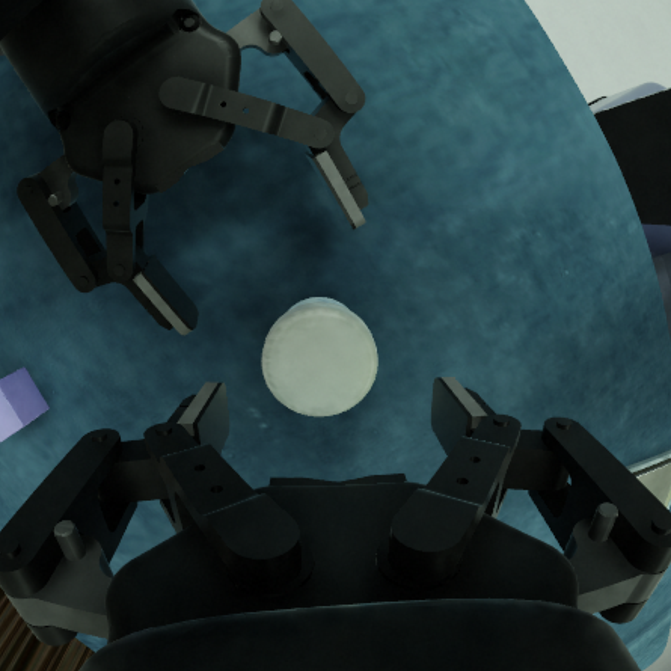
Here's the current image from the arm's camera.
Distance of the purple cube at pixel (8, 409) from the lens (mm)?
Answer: 201
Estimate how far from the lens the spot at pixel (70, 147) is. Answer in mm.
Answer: 120
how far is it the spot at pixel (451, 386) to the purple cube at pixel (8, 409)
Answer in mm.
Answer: 269
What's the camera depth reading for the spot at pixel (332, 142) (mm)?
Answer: 149
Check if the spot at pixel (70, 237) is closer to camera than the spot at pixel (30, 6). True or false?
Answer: False
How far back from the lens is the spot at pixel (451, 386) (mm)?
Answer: 136
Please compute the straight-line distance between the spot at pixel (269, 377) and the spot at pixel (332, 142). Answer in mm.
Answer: 108
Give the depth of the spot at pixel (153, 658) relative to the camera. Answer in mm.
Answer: 22
